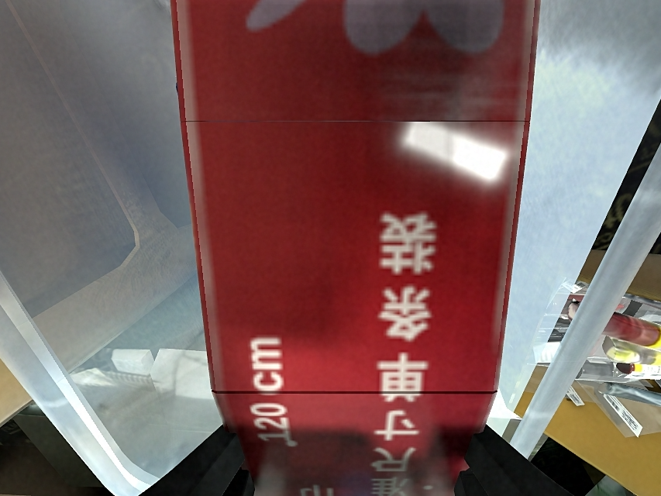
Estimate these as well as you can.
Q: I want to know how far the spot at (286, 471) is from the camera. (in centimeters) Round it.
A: The camera is 7 cm from the spot at (286, 471).
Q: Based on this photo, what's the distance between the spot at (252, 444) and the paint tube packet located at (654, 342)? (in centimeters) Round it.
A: Looks like 45 cm.
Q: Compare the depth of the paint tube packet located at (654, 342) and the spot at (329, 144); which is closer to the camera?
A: The spot at (329, 144) is in front.
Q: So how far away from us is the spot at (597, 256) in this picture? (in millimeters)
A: Estimated at 329 mm.
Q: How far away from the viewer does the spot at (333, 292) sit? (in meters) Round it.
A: 0.05 m, roughly.
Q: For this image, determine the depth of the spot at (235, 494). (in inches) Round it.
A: Maybe 3 in.
